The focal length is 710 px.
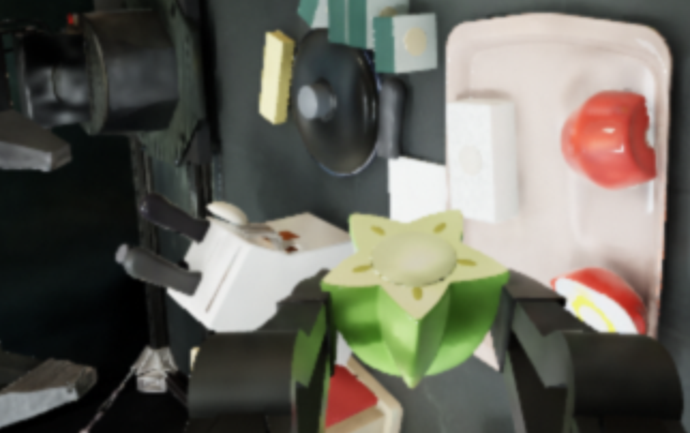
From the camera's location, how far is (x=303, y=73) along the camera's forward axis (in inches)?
22.38

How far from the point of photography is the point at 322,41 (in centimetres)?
54.0

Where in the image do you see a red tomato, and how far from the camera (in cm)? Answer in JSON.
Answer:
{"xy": [626, 157], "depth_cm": 34.0}

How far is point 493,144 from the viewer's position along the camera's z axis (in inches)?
16.08

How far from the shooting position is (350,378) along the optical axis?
1.987 feet

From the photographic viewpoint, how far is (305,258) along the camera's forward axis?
1.780 ft

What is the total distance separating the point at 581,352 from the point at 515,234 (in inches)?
12.23

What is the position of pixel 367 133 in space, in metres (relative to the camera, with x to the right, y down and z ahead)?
(0.017, -0.063, 0.523)

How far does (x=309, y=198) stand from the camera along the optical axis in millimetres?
629

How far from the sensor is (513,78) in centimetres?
41.0

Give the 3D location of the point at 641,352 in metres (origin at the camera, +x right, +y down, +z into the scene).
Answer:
(0.056, 0.025, 0.134)

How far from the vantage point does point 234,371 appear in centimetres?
13.6
